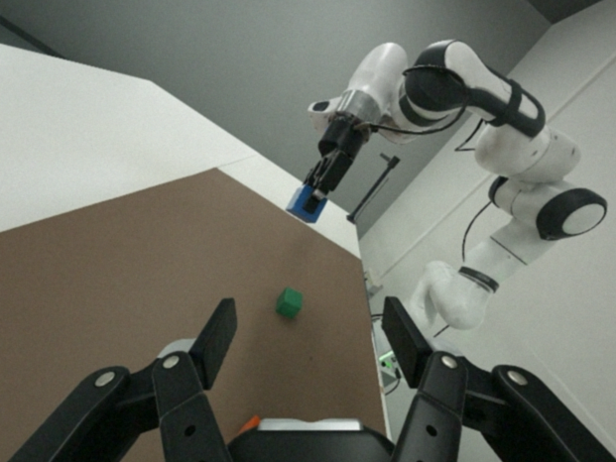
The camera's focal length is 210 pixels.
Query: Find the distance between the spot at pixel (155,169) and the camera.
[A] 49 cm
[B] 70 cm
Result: B
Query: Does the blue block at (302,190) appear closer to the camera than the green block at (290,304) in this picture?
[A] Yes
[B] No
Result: A
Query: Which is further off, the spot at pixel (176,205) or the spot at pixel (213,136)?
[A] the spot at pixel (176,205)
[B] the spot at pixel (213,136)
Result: B
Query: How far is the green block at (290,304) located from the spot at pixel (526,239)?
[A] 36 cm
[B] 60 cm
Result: B
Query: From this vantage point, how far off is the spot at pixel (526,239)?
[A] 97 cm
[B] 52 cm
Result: B
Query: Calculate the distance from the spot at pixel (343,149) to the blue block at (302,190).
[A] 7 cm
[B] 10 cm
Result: B
